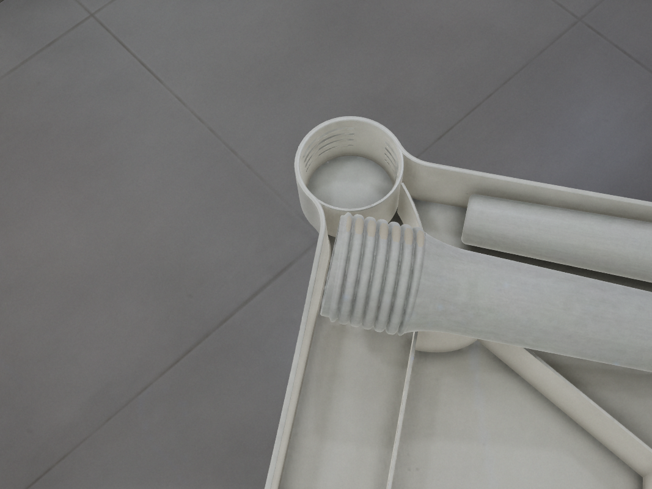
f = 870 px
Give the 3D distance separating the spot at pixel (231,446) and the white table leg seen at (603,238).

about 0.85 m

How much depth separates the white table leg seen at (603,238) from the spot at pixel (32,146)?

about 0.97 m

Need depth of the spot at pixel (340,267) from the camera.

about 0.39 m

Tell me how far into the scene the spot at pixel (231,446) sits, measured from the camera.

about 1.21 m

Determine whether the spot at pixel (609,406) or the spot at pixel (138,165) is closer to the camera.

the spot at pixel (609,406)

